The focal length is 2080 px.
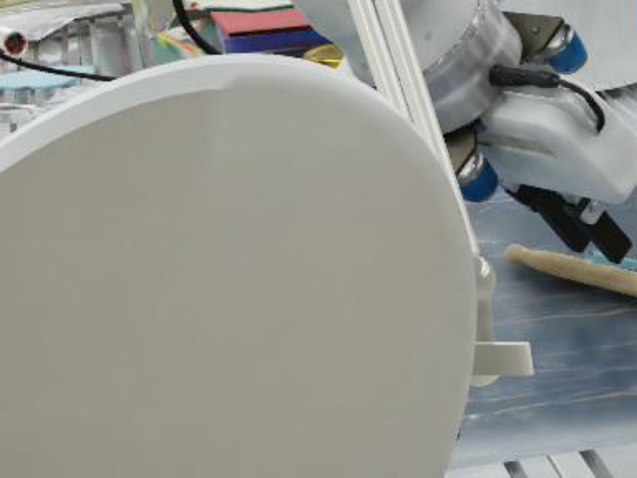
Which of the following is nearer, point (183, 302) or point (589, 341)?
point (183, 302)

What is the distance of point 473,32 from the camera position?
1168 millimetres

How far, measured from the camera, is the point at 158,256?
625 mm

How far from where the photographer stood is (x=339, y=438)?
672 mm

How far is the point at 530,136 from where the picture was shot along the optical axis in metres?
1.180

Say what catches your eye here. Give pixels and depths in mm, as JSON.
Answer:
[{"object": "wooden stick", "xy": [523, 256], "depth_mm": 1380}]

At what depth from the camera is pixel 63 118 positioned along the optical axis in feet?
1.973

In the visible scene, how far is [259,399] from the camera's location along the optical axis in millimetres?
655

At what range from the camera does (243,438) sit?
0.657 m

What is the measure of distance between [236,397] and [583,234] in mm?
697

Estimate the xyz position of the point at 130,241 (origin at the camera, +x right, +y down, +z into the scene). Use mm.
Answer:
(-56, 1, 619)

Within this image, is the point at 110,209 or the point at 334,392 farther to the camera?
the point at 334,392

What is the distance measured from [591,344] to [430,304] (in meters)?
0.573

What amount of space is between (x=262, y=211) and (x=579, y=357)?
604 mm

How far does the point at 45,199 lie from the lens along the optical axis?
1.979 feet

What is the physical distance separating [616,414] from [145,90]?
0.568 m

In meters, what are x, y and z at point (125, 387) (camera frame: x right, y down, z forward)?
(-0.059, 0.045, 0.633)

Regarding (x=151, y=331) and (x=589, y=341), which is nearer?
(x=151, y=331)
